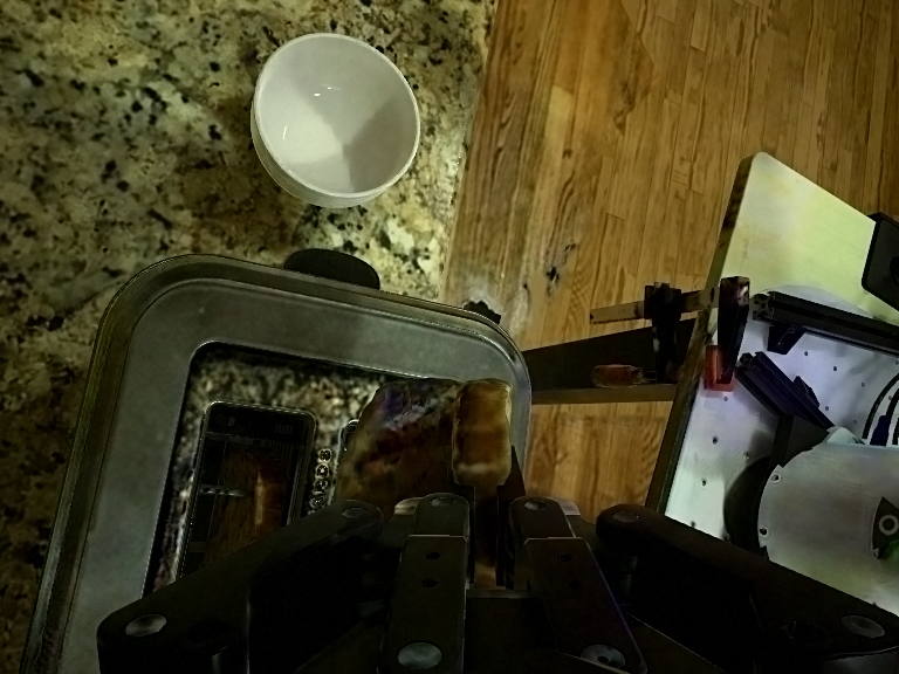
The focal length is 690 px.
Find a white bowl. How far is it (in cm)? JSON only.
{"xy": [351, 110], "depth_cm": 49.2}
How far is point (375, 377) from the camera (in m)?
0.30
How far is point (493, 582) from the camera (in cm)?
17.5
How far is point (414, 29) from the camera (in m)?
0.53
